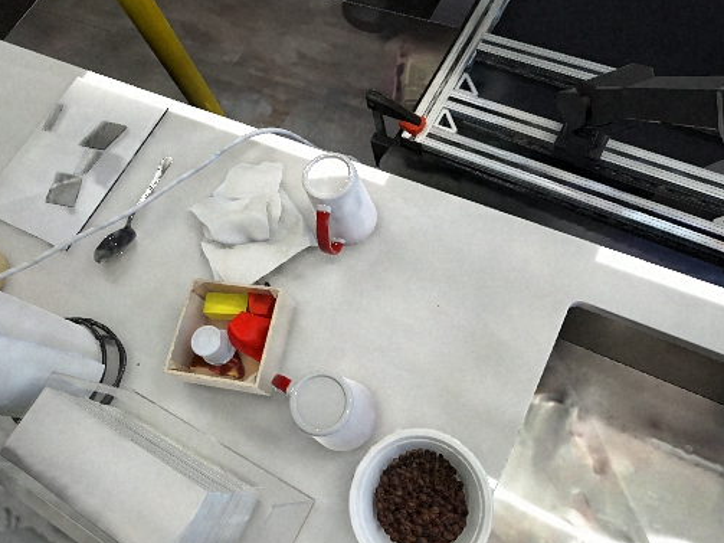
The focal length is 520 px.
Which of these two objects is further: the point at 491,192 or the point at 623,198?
the point at 491,192

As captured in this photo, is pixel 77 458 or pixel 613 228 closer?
pixel 77 458

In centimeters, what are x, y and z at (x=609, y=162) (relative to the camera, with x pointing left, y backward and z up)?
(-35.2, -74.7, 15.6)

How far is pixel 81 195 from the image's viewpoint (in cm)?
86.9

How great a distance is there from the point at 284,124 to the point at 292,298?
138.0cm

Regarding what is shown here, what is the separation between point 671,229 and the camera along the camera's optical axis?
0.693 m

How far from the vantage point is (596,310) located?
2.211ft

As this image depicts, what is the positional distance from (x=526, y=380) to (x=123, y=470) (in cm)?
46.5

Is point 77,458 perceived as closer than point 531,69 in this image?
Yes

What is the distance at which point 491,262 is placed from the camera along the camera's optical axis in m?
0.711

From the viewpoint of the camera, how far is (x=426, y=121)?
2.693 ft

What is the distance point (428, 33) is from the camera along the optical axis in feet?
6.649

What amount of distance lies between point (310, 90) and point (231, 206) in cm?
135.9

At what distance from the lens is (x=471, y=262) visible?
0.716m

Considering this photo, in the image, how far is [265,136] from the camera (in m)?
0.860

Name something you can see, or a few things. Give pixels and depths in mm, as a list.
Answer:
- white board (51, 195): 875 mm
- coffee beans (438, 471): 607 mm
- white napkin (261, 228): 756 mm
- red white mug (343, 228): 718 mm

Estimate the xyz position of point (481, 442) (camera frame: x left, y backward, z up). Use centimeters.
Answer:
(-14.4, -62.4, -20.7)

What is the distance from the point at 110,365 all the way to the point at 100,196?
0.959 ft
